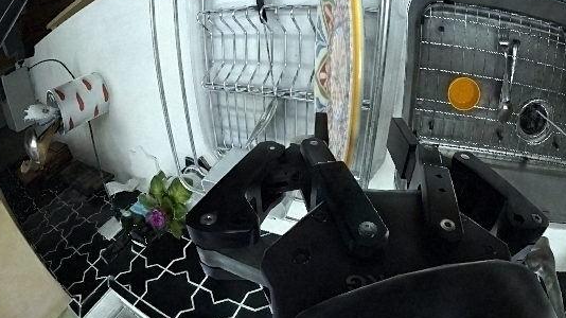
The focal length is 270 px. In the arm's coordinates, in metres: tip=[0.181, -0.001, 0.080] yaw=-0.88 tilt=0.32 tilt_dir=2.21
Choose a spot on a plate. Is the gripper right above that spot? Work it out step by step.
Plate: pixel (341, 30)
Where the gripper would land: (377, 83)
Error right in the image ≈ -0.038 m
Error up in the image ≈ 0.052 m
Image right, in the arm's axes = (cos(yaw), sin(yaw)) = (cos(-0.88), sin(-0.88)) = (0.637, -0.771)
Image up, in the arm's axes = (-sin(yaw), cos(yaw)) = (0.771, 0.637)
Move = error right * image right + error up * image up = -0.038 * (0.637, -0.771) + 0.052 * (0.771, 0.637) = (0.016, 0.062) m
Goal = tip + move = (0.181, -0.001) + (0.016, 0.062) = (0.197, 0.061) m
Length of the move = sqrt(0.016^2 + 0.062^2) = 0.064 m
Lined up (within 0.02 m)? 0.064 >= 0.02, so no
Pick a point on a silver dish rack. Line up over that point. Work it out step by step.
Silver dish rack: pixel (170, 134)
Where the gripper would land: (377, 83)
Error right in the image ≈ -0.321 m
Error up in the image ≈ -0.125 m
Image right, in the arm's axes = (cos(yaw), sin(yaw)) = (cos(-0.88), sin(-0.88)) = (0.637, -0.771)
Image up, in the arm's axes = (-sin(yaw), cos(yaw)) = (0.771, 0.637)
Move = error right * image right + error up * image up = -0.321 * (0.637, -0.771) + (-0.125) * (0.771, 0.637) = (-0.301, 0.168) m
Goal = tip + move = (0.181, -0.001) + (-0.301, 0.168) = (-0.120, 0.167) m
Length of the move = sqrt((-0.301)^2 + 0.168^2) = 0.345 m
Lined up before moving (within 0.02 m)? 0.345 >= 0.02, so no
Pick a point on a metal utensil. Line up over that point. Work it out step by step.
Metal utensil: pixel (269, 113)
Where the gripper would land: (377, 83)
Error right in the image ≈ -0.151 m
Error up in the image ≈ -0.081 m
Image right, in the arm's axes = (cos(yaw), sin(yaw)) = (cos(-0.88), sin(-0.88)) = (0.637, -0.771)
Image up, in the arm's axes = (-sin(yaw), cos(yaw)) = (0.771, 0.637)
Move = error right * image right + error up * image up = -0.151 * (0.637, -0.771) + (-0.081) * (0.771, 0.637) = (-0.159, 0.065) m
Goal = tip + move = (0.181, -0.001) + (-0.159, 0.065) = (0.022, 0.064) m
Length of the move = sqrt((-0.159)^2 + 0.065^2) = 0.172 m
Lined up before moving (within 0.02 m)? 0.172 >= 0.02, so no
